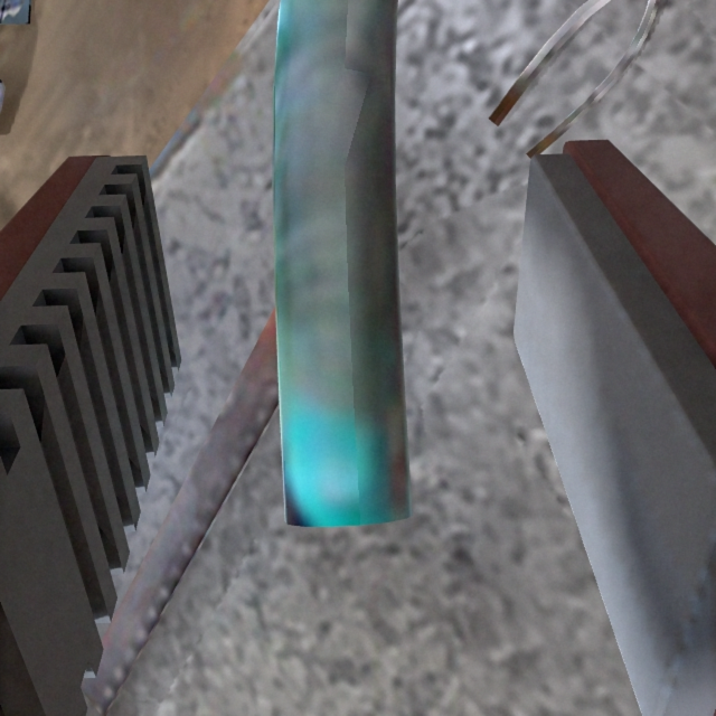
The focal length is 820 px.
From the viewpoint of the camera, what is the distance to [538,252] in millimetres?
66

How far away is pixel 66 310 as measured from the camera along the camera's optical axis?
46mm

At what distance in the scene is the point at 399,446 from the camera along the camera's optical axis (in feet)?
0.245

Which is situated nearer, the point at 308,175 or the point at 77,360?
the point at 77,360

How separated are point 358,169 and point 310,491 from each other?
29 millimetres

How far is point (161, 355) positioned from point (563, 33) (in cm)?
11.7

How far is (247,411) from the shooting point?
0.612 ft

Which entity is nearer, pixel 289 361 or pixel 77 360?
pixel 77 360

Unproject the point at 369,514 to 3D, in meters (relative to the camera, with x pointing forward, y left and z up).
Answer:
(0.072, -0.001, -0.014)

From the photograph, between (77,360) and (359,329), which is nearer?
(77,360)

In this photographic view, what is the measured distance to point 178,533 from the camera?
0.194 m

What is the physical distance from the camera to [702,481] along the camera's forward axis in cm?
3.7

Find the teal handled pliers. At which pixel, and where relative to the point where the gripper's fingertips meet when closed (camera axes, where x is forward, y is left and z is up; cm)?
(331, 141), offset (0.1, 0.1, 1.0)

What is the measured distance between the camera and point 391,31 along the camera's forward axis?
78 millimetres

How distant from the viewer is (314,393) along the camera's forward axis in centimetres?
7.3

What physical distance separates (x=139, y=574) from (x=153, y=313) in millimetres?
147

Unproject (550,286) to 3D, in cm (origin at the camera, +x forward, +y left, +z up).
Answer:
(6.2, -1.5, 0.5)

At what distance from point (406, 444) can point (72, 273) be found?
0.037 metres

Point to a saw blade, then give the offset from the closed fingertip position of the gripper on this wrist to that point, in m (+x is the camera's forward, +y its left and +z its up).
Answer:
(206, 478), offset (0.118, 0.034, -0.037)

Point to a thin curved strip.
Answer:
(519, 84)
